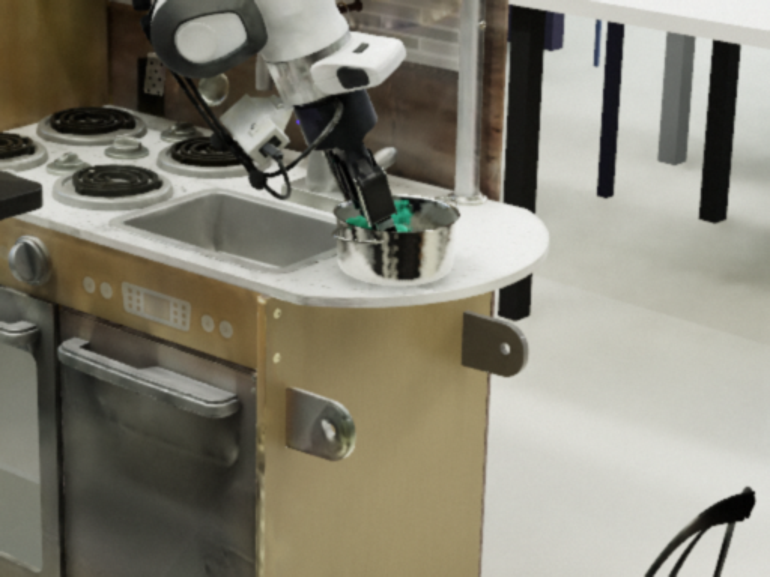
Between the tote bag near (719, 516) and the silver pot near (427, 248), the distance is 0.66 meters.
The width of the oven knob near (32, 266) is 0.04 meters.
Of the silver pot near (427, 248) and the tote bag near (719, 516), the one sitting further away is the silver pot.
